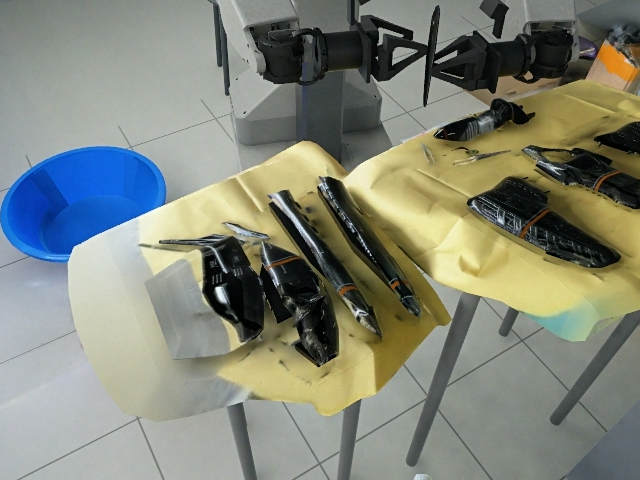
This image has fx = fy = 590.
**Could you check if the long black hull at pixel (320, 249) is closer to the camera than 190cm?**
yes

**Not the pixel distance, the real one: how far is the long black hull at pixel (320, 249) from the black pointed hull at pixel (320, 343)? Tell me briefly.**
Looks like 17.4cm.

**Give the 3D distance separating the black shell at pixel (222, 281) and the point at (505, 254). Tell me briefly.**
42.8cm or so.

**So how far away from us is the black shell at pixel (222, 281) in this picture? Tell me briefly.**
I'd estimate 91.8cm.

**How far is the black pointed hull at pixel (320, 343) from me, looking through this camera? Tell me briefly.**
82.2cm.

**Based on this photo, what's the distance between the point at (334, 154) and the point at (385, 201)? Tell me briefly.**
They're about 80.6cm apart.

